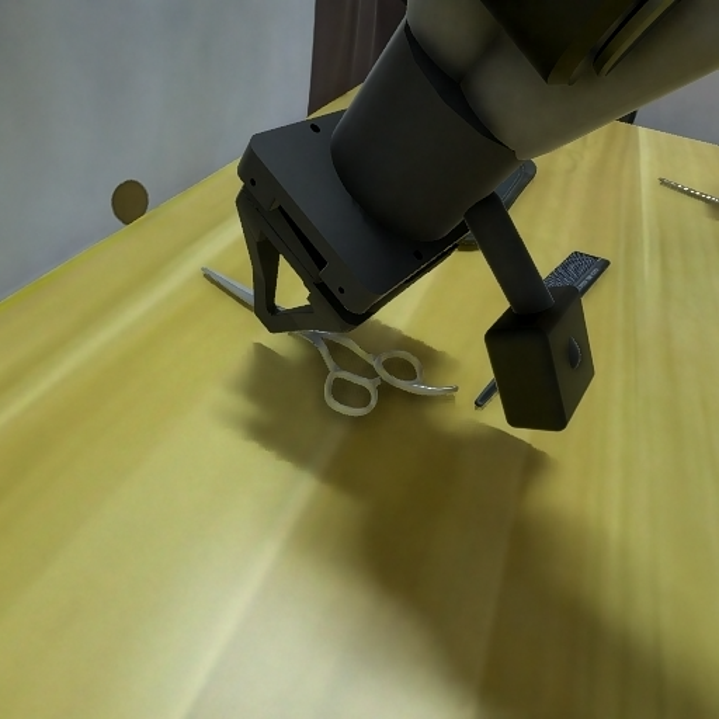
The surface at 531,525 is how far from the surface at 21,355?
Answer: 24.4 cm
What depth does the camera see the silver scissors at 385,377 at?
Answer: 24.8 cm
depth from camera for the surface at 226,225
Answer: 34.6 cm
Compute the depth of the surface at 68,687 in camera coordinates.
Answer: 14.6 cm
Of the two, the surface at 531,525 and the surface at 21,355, which is closest to the camera?
Answer: the surface at 531,525
Which is the more faraway one, the surface at 100,504 or the surface at 162,239?
Answer: the surface at 162,239
Say the depth of the surface at 641,473.
Answer: 23.0 cm
